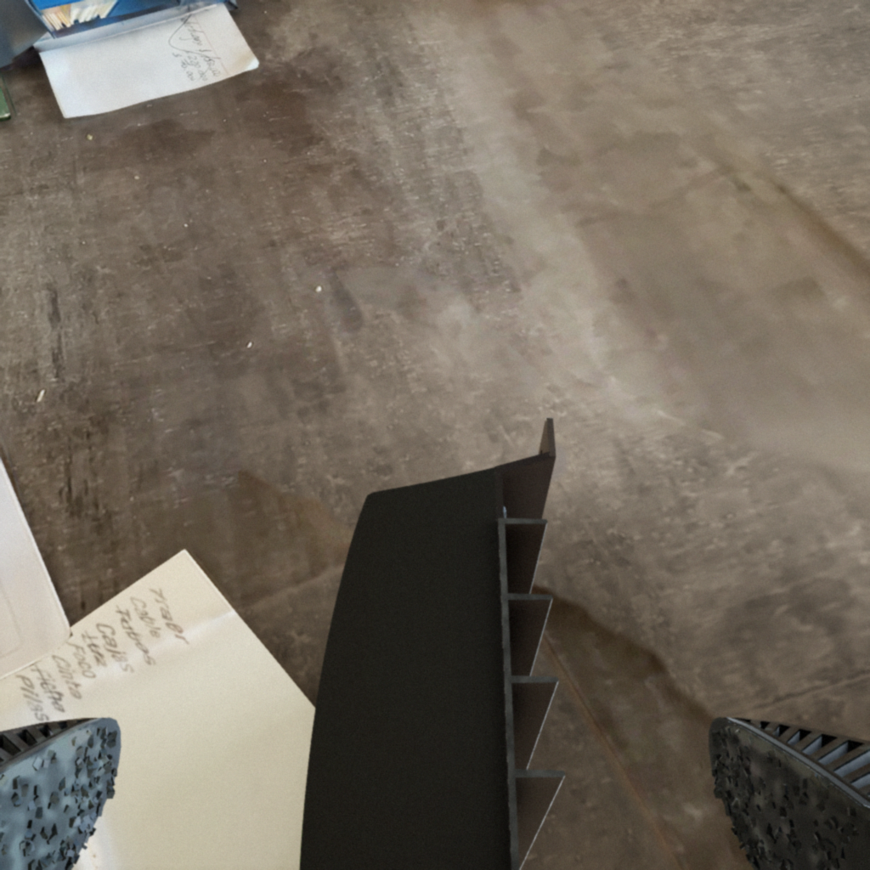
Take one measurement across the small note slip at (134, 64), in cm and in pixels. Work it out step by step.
Actual size ~ 9.9 cm
Endpoints: (52, 88), (242, 35)
Apparent size = sqrt((242 - 52)**2 + (88 - 35)**2) = 197 px
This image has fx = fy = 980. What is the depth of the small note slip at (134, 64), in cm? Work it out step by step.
Distance from the camera = focal length * actual size / apparent size = 980 * 9.9 / 197 = 49.2 cm
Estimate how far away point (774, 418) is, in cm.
37.3
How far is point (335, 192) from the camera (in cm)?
44.4
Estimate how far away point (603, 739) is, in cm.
30.3
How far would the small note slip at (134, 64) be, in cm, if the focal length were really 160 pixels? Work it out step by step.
Distance from the camera = focal length * actual size / apparent size = 160 * 9.9 / 197 = 8.0 cm
